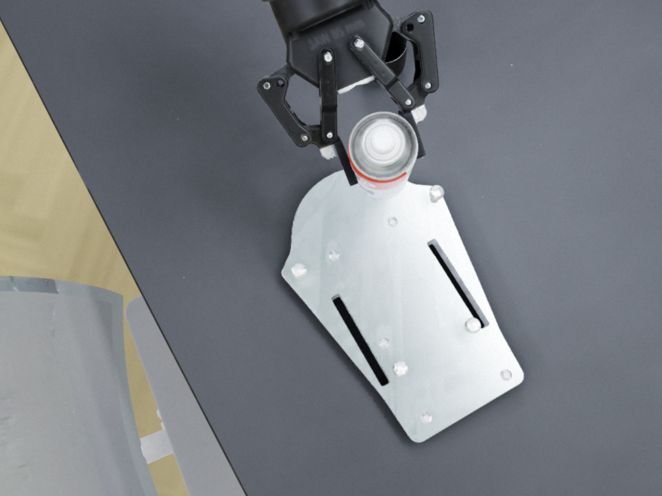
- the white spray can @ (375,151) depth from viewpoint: 16.0 inches.
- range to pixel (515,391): 22.3 inches.
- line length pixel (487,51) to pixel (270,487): 20.6 inches.
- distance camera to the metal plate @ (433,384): 21.8 inches.
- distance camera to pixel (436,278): 22.8 inches.
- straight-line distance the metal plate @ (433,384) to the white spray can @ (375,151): 10.1 inches.
